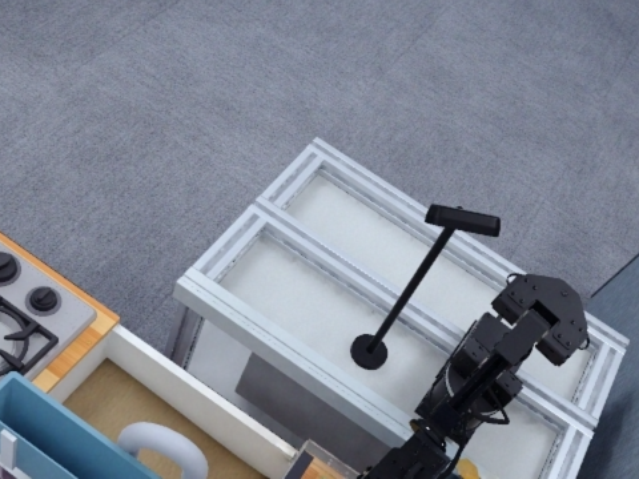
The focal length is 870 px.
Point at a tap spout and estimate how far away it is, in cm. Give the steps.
Location: (164, 442)
Endpoints: (122, 430), (207, 467)
Apparent size = sqrt((207 - 122)^2 + (467 - 430)^2) = 93 px
True size ≈ 10.0 cm
Distance = focal length * true size / apparent size = 870 * 10.0 / 93 = 93.5 cm
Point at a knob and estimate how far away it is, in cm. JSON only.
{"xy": [4, 264], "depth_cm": 119.7}
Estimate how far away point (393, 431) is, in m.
1.260
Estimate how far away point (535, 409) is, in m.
1.393
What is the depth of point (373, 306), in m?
1.426
